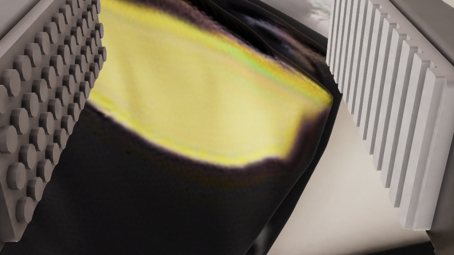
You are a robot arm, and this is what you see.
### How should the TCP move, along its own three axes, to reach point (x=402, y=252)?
Right by 4.4 inches; down by 8.1 inches; forward by 5.1 inches

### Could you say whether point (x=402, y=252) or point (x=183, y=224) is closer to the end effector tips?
Point (x=183, y=224)

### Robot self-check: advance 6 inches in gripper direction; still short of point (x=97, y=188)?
No

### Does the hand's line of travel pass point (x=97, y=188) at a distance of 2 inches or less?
No

